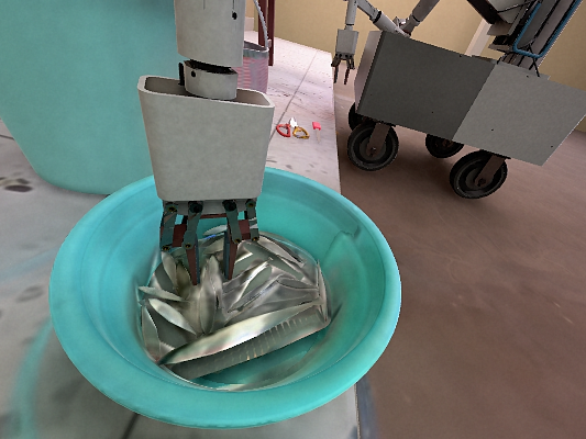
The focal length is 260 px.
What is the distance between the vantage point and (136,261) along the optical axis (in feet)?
0.971

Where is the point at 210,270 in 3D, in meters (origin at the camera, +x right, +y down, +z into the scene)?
(-0.097, 0.061, 0.319)

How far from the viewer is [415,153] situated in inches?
46.37

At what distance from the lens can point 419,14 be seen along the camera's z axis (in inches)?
43.44

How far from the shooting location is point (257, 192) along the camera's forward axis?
0.769 ft

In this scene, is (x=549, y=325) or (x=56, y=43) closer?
(x=56, y=43)

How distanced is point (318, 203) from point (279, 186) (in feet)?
0.208

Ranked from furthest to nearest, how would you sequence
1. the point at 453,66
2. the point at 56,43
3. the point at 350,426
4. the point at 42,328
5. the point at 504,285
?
1. the point at 453,66
2. the point at 504,285
3. the point at 56,43
4. the point at 42,328
5. the point at 350,426

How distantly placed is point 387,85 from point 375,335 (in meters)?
0.655

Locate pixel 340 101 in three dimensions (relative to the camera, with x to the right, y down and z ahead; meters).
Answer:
(0.320, -0.778, 1.685)

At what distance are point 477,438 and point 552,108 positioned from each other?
0.760 m

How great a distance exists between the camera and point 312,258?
0.387 metres

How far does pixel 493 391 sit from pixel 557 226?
0.852 metres

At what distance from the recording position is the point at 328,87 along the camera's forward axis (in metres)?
1.592

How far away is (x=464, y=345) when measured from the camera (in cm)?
42.7

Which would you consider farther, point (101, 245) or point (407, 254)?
point (407, 254)

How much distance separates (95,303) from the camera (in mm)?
212
